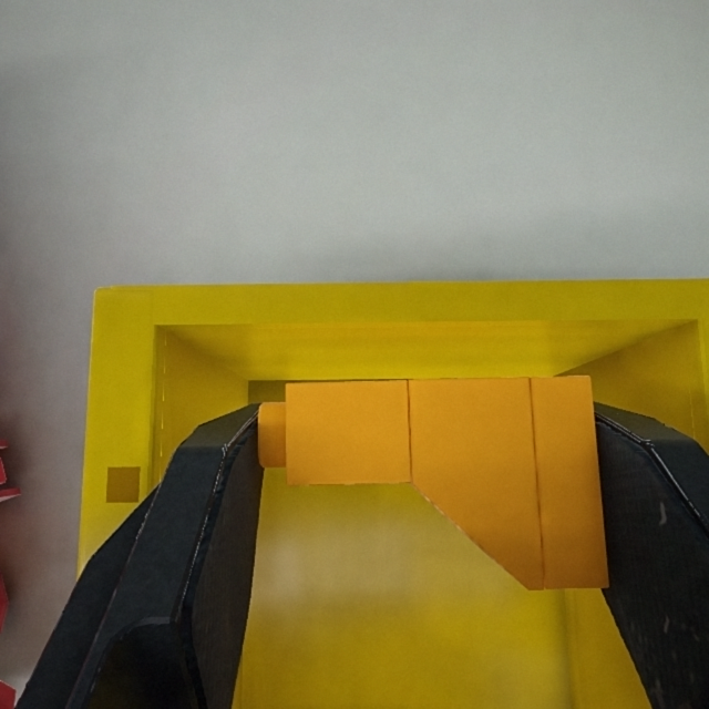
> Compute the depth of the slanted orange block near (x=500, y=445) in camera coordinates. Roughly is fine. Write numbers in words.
eight centimetres
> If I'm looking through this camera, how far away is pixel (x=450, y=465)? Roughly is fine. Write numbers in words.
eight centimetres
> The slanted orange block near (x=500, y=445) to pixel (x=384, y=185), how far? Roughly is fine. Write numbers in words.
twelve centimetres
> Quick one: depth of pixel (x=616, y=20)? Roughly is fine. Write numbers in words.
twenty centimetres
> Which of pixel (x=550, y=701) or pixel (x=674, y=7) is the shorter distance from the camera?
pixel (x=550, y=701)
